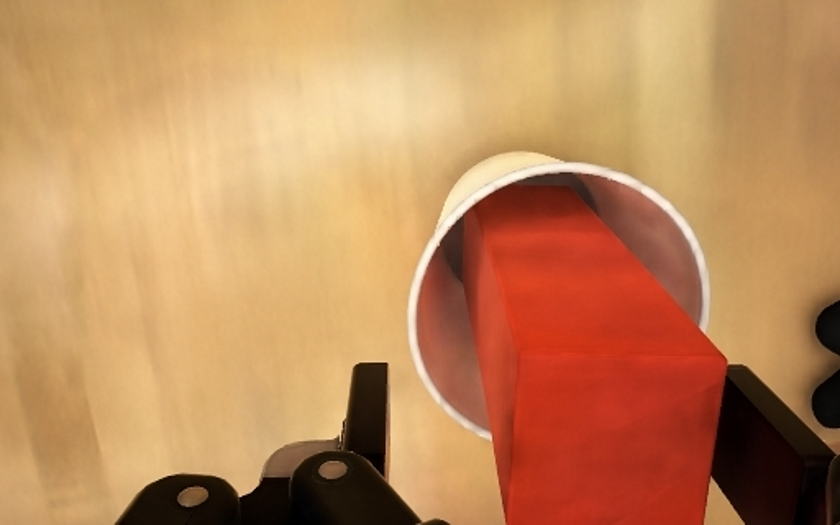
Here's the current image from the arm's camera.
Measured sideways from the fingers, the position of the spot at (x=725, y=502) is 4.0 in right.
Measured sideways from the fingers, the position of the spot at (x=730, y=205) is 3.6 in right.
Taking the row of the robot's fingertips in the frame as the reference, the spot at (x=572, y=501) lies below it.
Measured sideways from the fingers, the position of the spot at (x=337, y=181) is 2.0 in left.
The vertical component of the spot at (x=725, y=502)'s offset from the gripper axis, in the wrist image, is 4.6 in down.
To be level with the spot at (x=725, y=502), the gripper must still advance 5.1 in.
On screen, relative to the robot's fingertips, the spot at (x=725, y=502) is lower.
